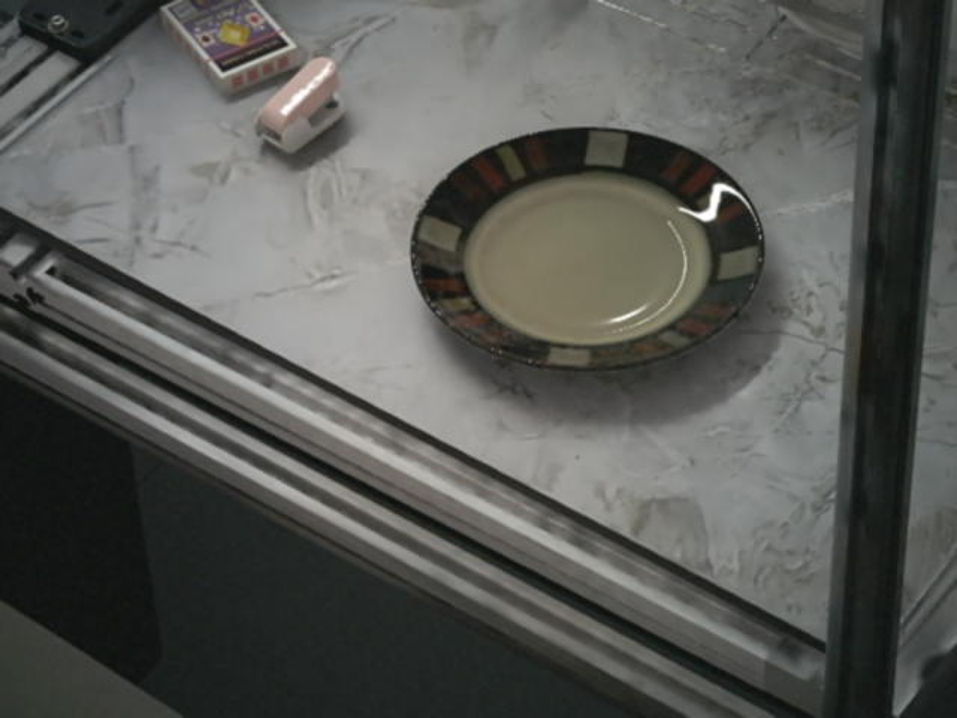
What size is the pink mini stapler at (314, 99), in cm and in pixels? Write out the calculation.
True size: about 6.5 cm
Edge pixels: (271, 143), (339, 75)
Apparent size = sqrt((339 - 271)^2 + (143 - 75)^2) = 96 px
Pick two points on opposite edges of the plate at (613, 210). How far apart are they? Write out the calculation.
True size: about 22.8 cm
Edge pixels: (409, 249), (765, 249)
Apparent size = 765 - 409 = 356 px
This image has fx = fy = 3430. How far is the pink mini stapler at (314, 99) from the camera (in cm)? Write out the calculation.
Depth = focal length * true size / apparent size = 3430 * 6.5 / 96 = 232.2 cm
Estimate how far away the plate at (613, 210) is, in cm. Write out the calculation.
Depth = focal length * true size / apparent size = 3430 * 22.8 / 356 = 219.7 cm
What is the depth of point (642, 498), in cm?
209.2
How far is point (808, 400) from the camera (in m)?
2.144
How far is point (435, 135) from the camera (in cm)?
232.6
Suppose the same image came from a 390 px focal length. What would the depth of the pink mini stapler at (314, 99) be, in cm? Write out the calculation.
Depth = focal length * true size / apparent size = 390 * 6.5 / 96 = 26.4 cm
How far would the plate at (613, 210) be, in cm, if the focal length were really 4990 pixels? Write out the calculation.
Depth = focal length * true size / apparent size = 4990 * 22.8 / 356 = 319.6 cm
